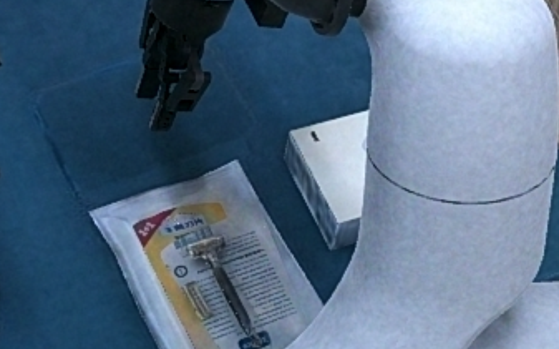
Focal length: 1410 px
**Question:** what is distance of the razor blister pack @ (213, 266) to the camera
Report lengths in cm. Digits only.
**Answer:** 136

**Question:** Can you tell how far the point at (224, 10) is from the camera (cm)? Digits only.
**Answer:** 131

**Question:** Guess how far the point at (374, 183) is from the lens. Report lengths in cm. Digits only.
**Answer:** 81

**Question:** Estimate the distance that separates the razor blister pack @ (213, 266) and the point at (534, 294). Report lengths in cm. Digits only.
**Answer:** 49

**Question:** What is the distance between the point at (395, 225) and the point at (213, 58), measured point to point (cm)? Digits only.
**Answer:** 77

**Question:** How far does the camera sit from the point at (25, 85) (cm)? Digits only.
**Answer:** 149

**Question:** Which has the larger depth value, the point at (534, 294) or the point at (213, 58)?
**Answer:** point at (213, 58)

